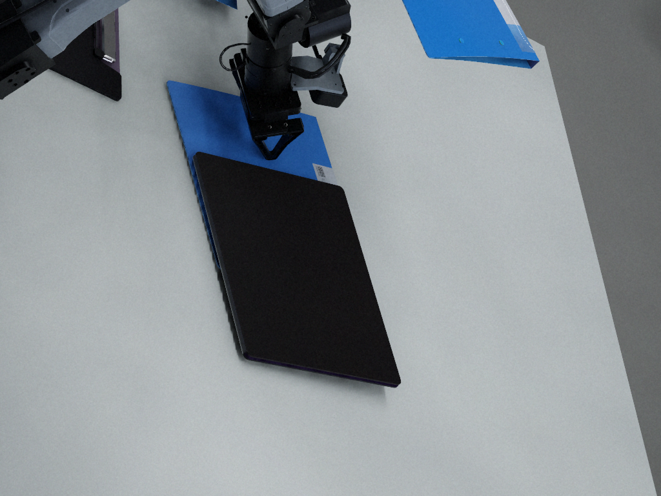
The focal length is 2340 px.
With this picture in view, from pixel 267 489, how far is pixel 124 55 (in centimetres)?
64.5

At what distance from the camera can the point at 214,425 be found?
8.555 feet

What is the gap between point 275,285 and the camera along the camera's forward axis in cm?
280.7

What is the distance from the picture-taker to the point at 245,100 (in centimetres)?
290.3

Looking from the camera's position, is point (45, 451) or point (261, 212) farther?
point (261, 212)

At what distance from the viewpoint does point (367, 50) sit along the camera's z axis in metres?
3.33

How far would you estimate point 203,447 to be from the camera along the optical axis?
101.29 inches

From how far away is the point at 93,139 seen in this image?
279.2 cm

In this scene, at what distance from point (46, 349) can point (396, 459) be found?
489mm

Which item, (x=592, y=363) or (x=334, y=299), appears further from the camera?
(x=592, y=363)

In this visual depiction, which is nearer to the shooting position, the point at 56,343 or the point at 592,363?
the point at 56,343

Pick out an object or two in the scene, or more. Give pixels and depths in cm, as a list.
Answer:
- black rectangular slab (290,303): 280.1 cm

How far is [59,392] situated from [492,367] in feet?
2.43

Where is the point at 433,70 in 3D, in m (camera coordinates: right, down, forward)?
(0.150, -0.259, 3.408)

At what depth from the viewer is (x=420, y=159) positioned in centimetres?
323.2

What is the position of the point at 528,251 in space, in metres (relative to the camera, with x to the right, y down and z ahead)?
(0.277, 0.005, 3.262)

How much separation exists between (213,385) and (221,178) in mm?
332

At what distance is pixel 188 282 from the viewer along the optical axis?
2.74 m
